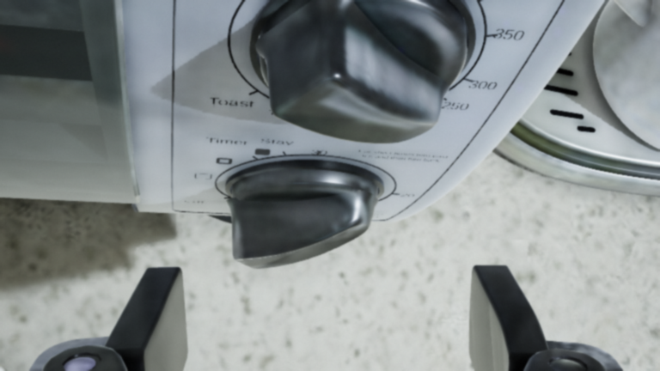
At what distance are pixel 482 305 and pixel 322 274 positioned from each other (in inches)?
4.59

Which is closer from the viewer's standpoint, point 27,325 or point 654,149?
point 27,325

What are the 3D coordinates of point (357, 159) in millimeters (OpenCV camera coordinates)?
(6, -6, 173)

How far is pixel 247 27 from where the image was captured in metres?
0.13

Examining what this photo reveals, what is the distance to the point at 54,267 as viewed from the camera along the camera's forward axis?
0.811ft

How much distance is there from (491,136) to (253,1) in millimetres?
64

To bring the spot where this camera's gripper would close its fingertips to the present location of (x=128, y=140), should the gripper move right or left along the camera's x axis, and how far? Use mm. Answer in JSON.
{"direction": "left", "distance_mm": 40}

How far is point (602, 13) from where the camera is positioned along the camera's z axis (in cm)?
28.1

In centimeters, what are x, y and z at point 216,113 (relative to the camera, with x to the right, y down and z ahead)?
(-2.2, -1.4, 15.2)

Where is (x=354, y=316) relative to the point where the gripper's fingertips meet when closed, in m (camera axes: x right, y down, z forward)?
(0.009, 0.019, 0.092)

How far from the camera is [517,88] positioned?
0.15 m

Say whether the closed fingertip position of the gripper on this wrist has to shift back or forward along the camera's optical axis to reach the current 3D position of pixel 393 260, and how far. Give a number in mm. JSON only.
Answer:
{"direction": "forward", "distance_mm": 99}

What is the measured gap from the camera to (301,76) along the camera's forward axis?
0.12 metres

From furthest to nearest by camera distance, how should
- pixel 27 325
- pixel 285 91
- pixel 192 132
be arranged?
pixel 27 325 > pixel 192 132 > pixel 285 91

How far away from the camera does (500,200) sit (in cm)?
28.2

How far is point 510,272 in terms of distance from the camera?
0.512 ft

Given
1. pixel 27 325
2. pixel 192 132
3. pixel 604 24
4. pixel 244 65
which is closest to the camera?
pixel 244 65

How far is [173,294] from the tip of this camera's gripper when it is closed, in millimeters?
35

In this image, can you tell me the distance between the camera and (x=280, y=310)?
0.26m

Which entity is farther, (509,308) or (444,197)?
(444,197)

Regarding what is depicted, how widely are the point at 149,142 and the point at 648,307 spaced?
7.92 inches

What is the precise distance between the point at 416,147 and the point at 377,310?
0.355ft

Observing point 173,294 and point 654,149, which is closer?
point 173,294

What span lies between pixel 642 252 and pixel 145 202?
0.18 meters

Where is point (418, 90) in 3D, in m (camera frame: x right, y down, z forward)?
(0.015, -0.016, 0.131)

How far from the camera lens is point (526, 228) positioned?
28.2cm

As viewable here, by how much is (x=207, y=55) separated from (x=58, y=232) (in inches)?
5.43
